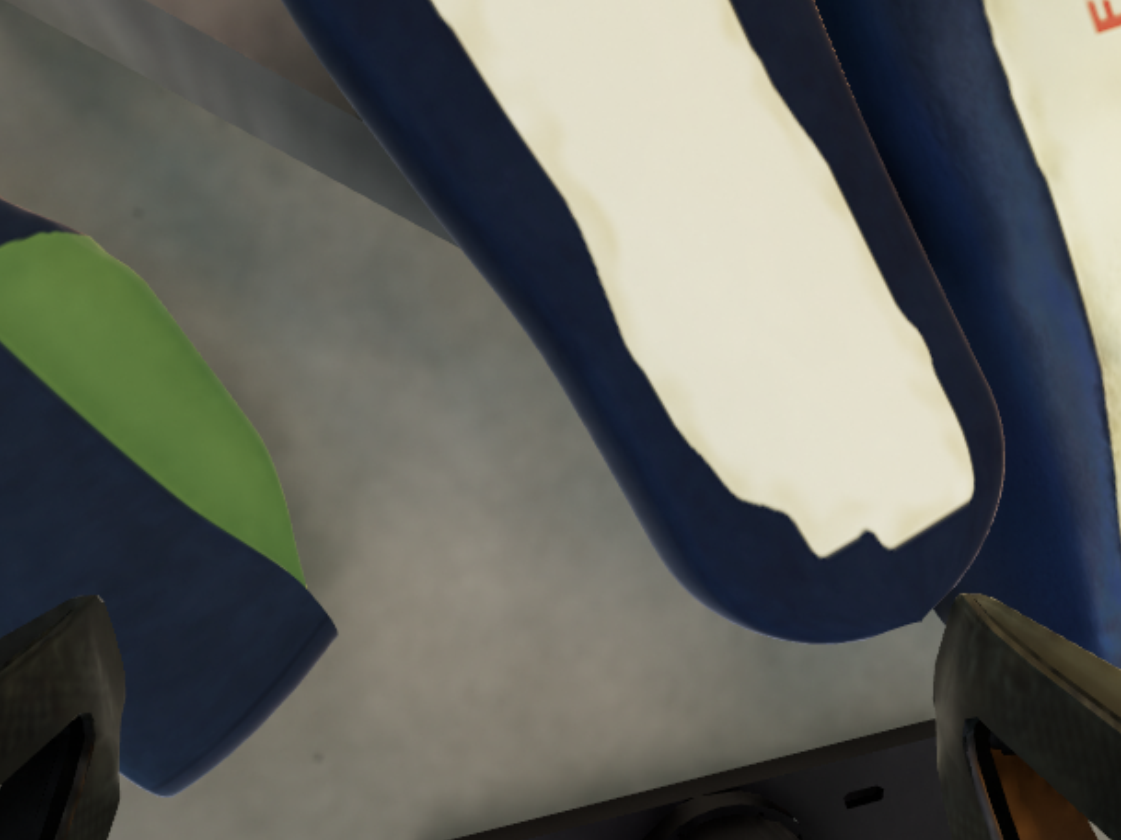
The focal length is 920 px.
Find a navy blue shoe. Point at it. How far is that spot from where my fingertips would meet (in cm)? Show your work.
Where the fingertips would meet: pixel (517, 648), depth ≈ 9.9 cm
Navy blue shoe: pixel (825, 371), depth ≈ 15.0 cm
Forward = object depth - fingertip depth = 15.0 - 9.9 = 5.1 cm
Right of the fingertips ≈ 5.1 cm
Down from the fingertips ≈ -2.9 cm
Distance = sqrt(forward^2 + right^2 + down^2) = sqrt(5.1^2 + 5.1^2 + (-2.9)^2) = 7.8 cm
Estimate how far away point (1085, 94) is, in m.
0.160
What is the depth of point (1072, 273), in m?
0.162
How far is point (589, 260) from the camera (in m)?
0.146
